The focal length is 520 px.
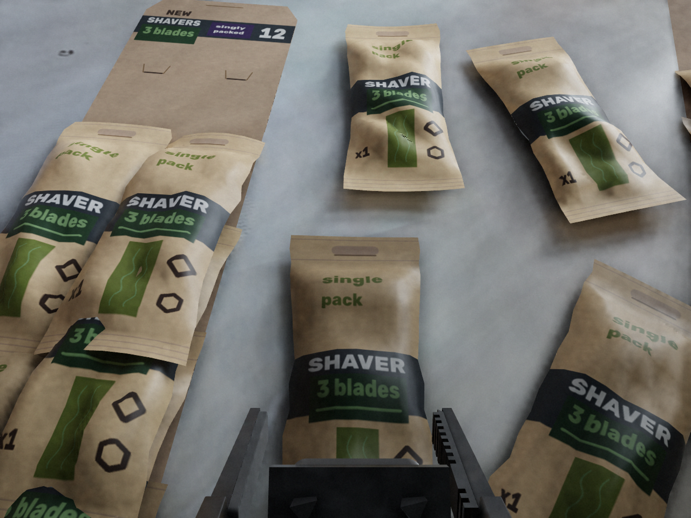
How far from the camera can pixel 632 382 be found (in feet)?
0.705

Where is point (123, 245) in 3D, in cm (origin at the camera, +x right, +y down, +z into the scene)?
(-10.1, -0.6, 23.8)

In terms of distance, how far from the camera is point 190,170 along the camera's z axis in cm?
27.6

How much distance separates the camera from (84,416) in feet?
0.641

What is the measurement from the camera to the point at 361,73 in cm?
32.8

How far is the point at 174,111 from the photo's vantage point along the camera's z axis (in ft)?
1.071

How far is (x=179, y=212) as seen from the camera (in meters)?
0.249

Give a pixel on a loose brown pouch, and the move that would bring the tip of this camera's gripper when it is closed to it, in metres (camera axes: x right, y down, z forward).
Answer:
(370, 345), offset (0.009, -0.025, 0.029)

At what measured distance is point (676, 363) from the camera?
0.221m

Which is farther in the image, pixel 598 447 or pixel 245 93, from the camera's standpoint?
pixel 245 93

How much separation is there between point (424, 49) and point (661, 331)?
8.42 inches

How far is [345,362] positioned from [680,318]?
15.8 cm

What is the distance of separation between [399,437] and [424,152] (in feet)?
0.516

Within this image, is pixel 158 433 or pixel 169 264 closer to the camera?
pixel 158 433

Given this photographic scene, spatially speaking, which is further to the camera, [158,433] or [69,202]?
[69,202]

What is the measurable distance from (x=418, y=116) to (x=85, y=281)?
0.639 ft

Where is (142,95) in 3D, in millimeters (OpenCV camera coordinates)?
(-131, -105, 335)

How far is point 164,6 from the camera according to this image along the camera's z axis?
0.389 meters
